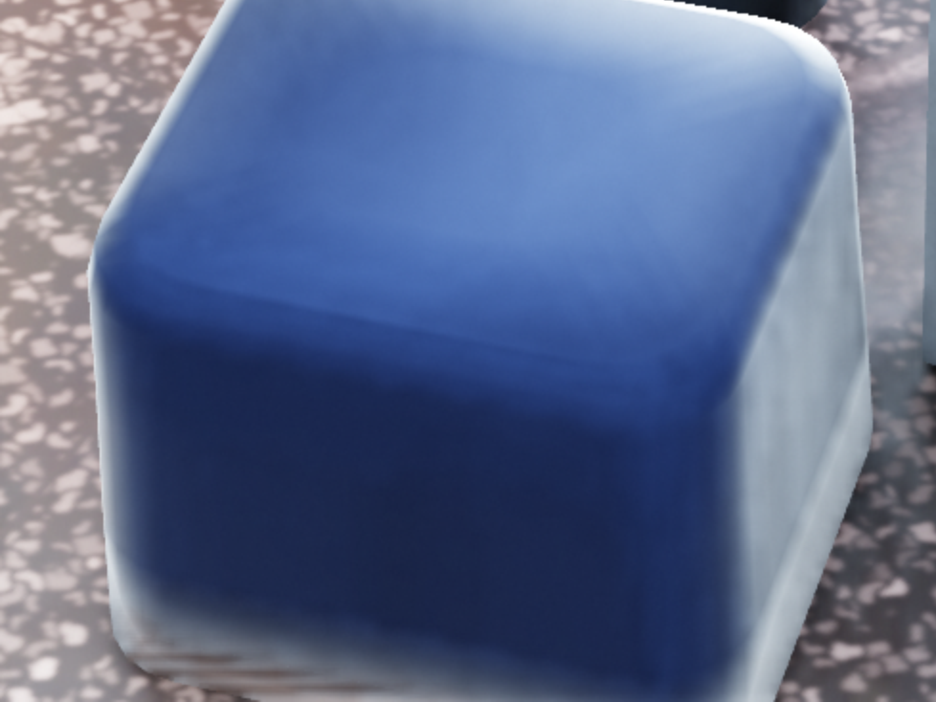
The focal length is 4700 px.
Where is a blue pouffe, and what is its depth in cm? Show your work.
Pixel: (588, 236)
Opposite edges: (91, 322), (867, 322)
Span in the image = 867 - 91 = 776 px
True span ≈ 39.5 cm
Depth = focal length × true span / span in the image = 4700 × 39.5 / 776 = 239.2 cm
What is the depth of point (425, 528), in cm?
220.8
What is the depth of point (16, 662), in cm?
235.0
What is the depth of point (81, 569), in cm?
239.4
